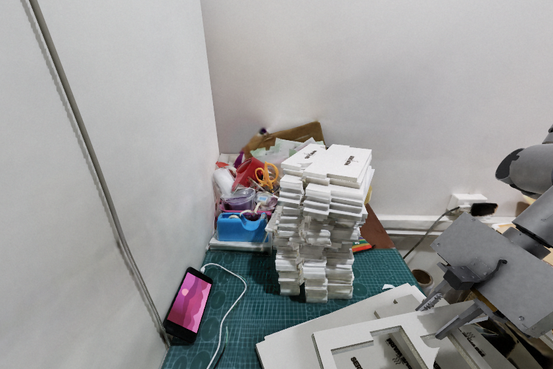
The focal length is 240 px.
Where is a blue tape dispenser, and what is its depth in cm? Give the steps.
Pixel: (246, 228)
Edges: (242, 241), (243, 211)
Apparent size = sqrt((243 - 242)^2 + (241 - 211)^2) = 30 px
True size: about 9.4 cm
Depth = focal length * true size / apparent size = 240 * 9.4 / 30 = 75.2 cm
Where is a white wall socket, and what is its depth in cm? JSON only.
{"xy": [475, 209], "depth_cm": 97.8}
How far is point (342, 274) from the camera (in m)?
0.561
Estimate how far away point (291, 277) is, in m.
0.582
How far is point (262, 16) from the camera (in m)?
0.731
